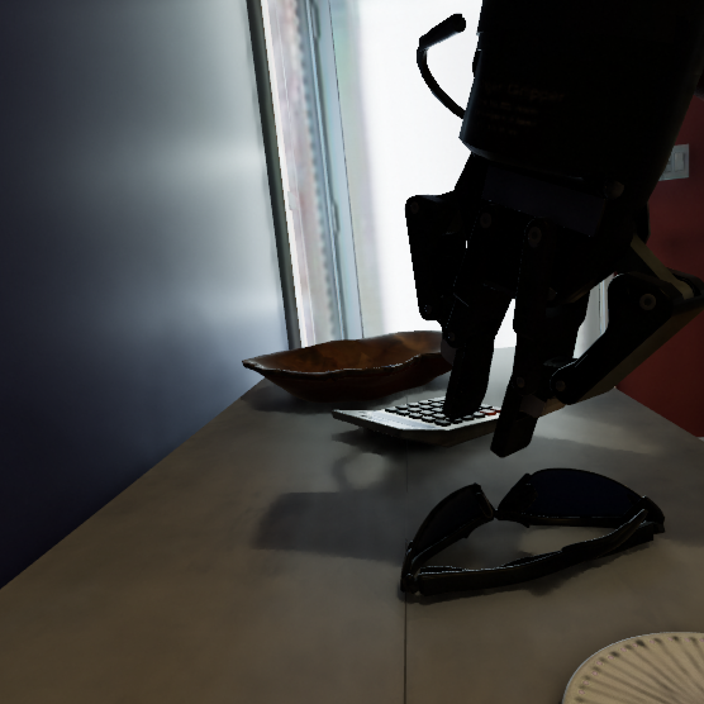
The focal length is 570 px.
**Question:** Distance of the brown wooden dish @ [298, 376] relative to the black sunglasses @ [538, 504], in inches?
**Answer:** approx 13.3 inches

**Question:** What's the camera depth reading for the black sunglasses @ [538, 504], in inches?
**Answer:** The camera is 12.3 inches from the black sunglasses @ [538, 504].

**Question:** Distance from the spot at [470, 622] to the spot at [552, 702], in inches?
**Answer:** approx 2.0 inches

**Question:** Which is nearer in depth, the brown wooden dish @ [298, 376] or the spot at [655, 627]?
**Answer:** The spot at [655, 627], I think.

